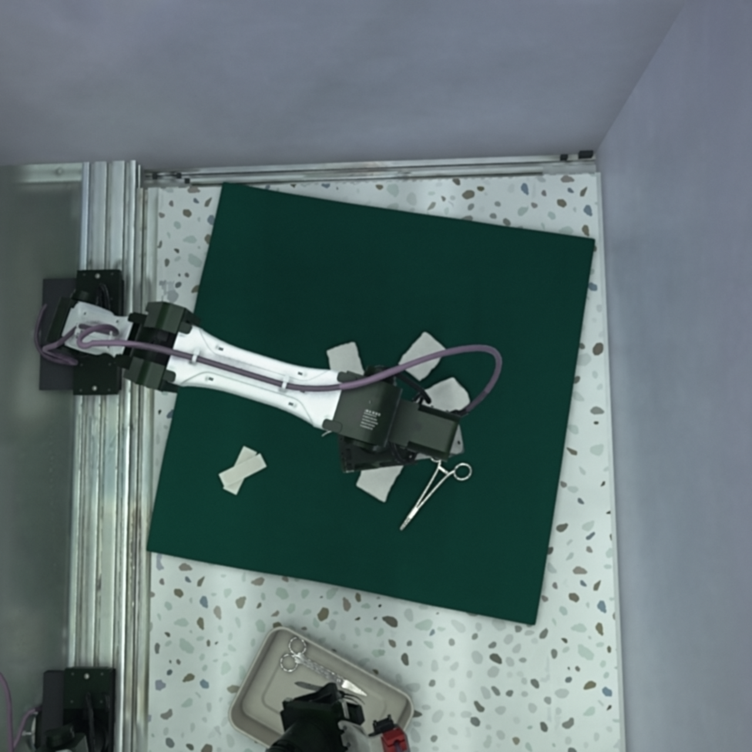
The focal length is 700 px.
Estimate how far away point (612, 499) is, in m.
1.065
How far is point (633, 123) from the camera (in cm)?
95.0
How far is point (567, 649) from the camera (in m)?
1.045
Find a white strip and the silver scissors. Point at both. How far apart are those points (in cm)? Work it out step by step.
White strip: at (255, 466), depth ≈ 109.3 cm
Silver scissors: at (336, 678), depth ≈ 105.4 cm
Gap across the image ≈ 33.7 cm
Depth gap = 109.3 - 105.4 = 3.9 cm
Straight-line distance = √(gap across the image² + depth gap²) = √(33.7² + 3.9²) = 33.9 cm
